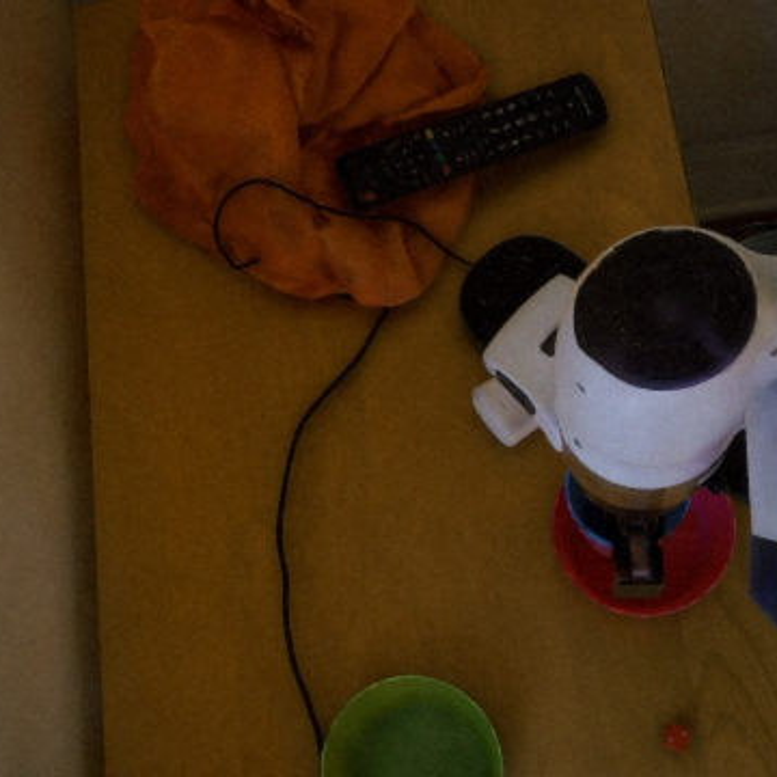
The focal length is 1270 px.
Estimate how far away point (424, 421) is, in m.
0.942
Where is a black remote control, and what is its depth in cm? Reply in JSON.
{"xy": [475, 147], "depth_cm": 96.2}
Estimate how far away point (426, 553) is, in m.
0.911
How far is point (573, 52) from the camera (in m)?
1.017
